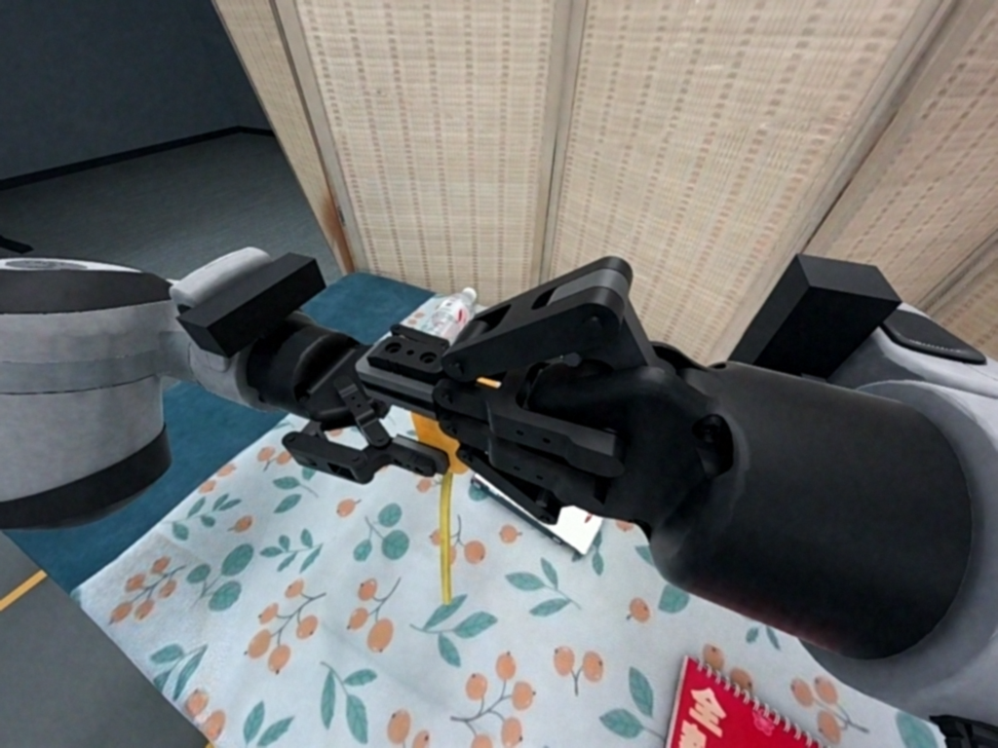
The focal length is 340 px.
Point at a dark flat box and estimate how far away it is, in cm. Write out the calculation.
Position in the image: (475, 482)
Opposite edges: (471, 477), (561, 544)
Apparent size = sqrt((561 - 471)^2 + (544 - 477)^2) = 112 px
Actual size ≈ 14.5 cm
Depth = focal length * actual size / apparent size = 340 * 14.5 / 112 = 44.0 cm
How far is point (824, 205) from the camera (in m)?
0.435
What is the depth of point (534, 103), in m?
0.663
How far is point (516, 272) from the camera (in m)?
0.920
